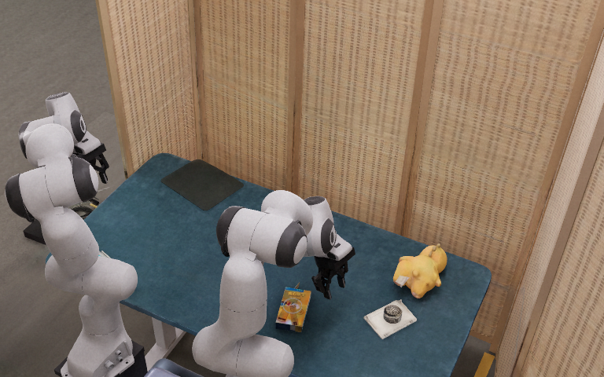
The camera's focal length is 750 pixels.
In camera coordinates, the yellow snack box @ (285, 322) has a depth of 7.7 feet.
The depth offset of the dark grey mat @ (185, 180) relative to the white flat rectangular slab @ (381, 330) is 1.7 feet.
Of the surface at (395, 61) and the surface at (557, 362), the more distant from the viewpoint is the surface at (395, 61).
The estimated distance from the yellow snack box @ (285, 322) to the surface at (140, 214) is 2.4 feet.
Of the surface at (441, 179) and the yellow plush toy @ (413, 276), the shallower in depth is the yellow plush toy @ (413, 276).
In the comparison between the surface at (273, 289) and the surface at (354, 140), the closer to the camera is the surface at (273, 289).
Measured from the camera, the surface at (381, 230) is 8.9 feet away.
